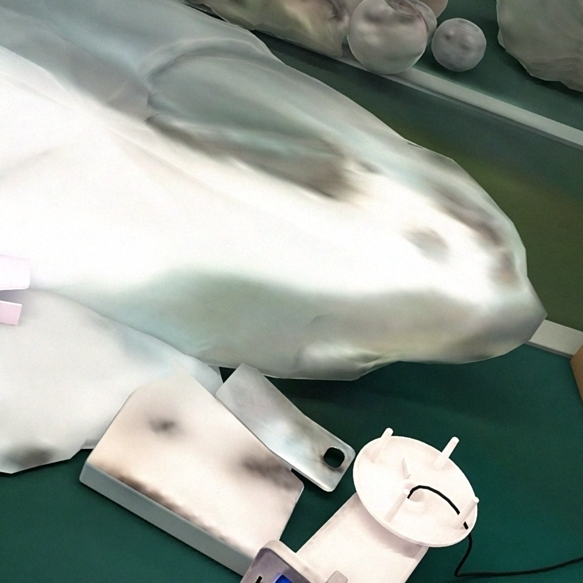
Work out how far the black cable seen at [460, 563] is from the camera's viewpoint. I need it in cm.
64 cm
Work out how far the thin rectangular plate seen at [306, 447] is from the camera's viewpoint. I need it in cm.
69 cm
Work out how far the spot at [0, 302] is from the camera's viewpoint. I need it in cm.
63 cm
